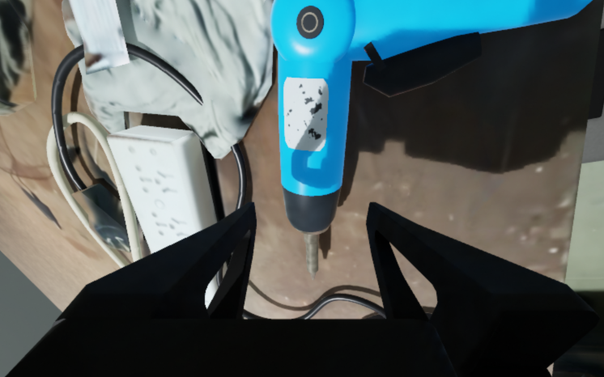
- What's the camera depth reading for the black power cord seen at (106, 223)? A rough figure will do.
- The black power cord seen at (106, 223) sits about 0.25 m away.
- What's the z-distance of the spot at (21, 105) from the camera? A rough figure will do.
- It's 0.22 m away.
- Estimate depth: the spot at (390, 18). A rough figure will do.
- Somewhere near 0.11 m.
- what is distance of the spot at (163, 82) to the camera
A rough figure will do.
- Approximately 0.17 m.
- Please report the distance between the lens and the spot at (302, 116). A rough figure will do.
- Close to 0.13 m.
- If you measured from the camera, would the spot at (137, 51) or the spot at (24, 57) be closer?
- The spot at (137, 51) is closer to the camera.
